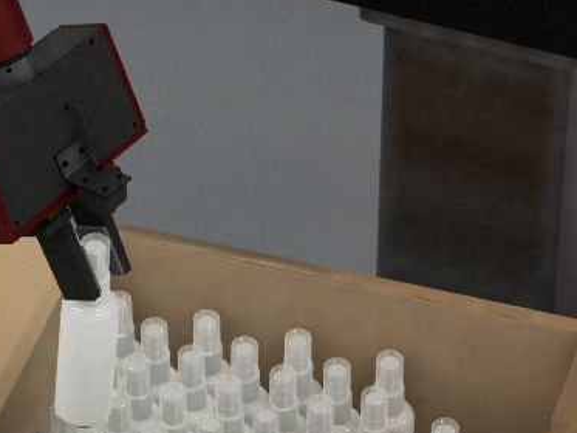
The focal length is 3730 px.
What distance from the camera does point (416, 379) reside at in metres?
2.764

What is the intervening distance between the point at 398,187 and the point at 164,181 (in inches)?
61.95

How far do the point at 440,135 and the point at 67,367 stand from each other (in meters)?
0.423

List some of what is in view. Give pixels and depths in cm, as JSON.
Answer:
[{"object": "white bottle", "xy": [85, 384], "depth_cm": 253.5}]

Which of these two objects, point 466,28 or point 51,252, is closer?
point 51,252

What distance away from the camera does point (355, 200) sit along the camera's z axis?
14.432ft

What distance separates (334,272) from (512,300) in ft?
0.732

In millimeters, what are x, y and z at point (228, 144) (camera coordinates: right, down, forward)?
(-72, -86, 4476)

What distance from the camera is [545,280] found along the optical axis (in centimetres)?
287.5

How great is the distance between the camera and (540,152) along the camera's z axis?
9.157ft

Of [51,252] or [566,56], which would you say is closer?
[51,252]

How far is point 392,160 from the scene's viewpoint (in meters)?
2.851

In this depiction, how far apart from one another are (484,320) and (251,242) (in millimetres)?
1656

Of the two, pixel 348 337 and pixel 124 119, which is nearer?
pixel 124 119

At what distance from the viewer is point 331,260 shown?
14.160ft

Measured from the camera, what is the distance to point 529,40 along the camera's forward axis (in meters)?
2.709

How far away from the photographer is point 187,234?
4.350m

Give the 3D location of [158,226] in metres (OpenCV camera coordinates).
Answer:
(-0.152, 0.012, 4.360)
